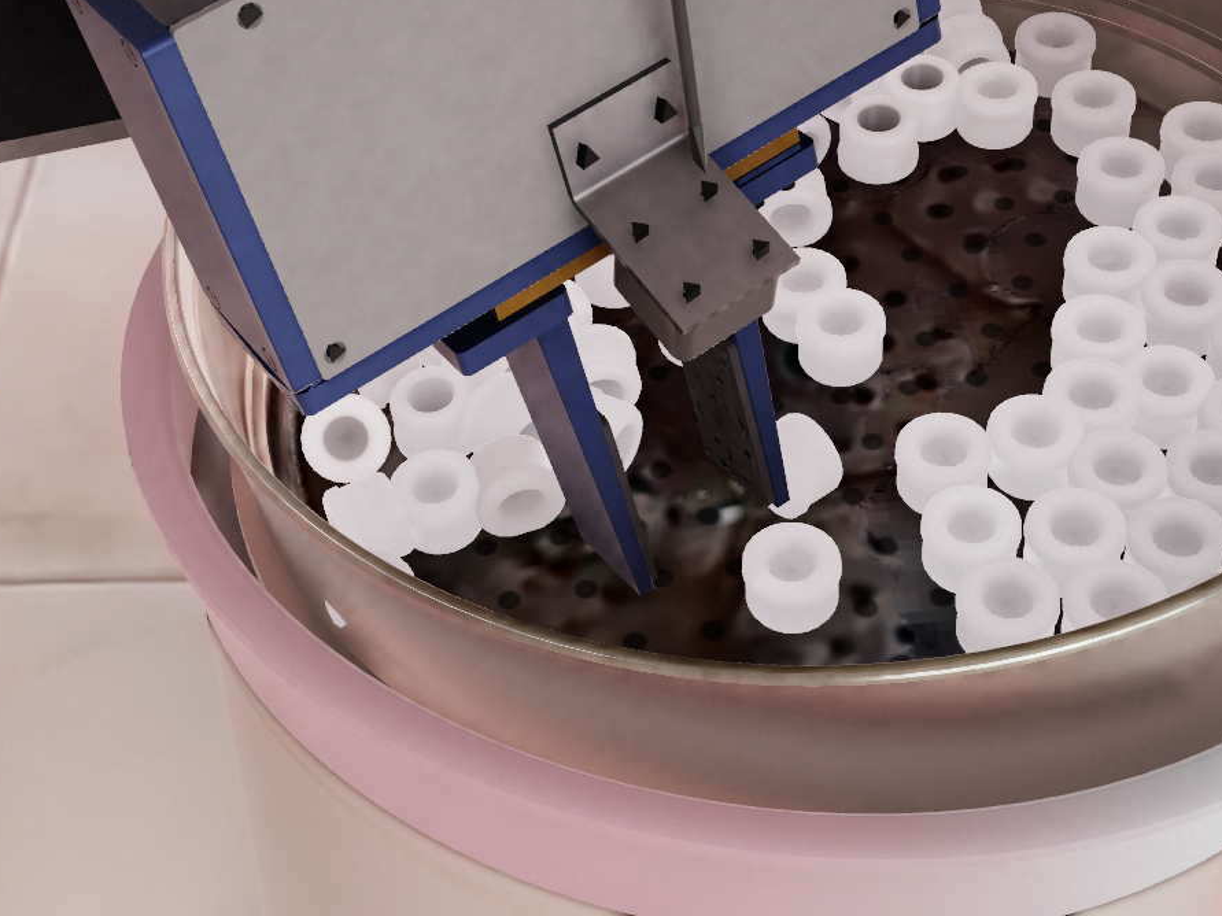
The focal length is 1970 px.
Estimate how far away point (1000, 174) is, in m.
0.585
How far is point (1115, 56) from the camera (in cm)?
60.3
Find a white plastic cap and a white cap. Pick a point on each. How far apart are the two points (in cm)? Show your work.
White plastic cap: pixel (517, 497), depth ≈ 50.9 cm
White cap: pixel (1084, 118), depth ≈ 57.3 cm
Offset in the image plane ≈ 19.6 cm
Depth offset = 57.3 − 50.9 = 6.4 cm
Distance = √(offset in the image plane² + depth offset²) = √(19.6² + 6.4²) = 20.6 cm
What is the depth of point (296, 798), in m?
0.505
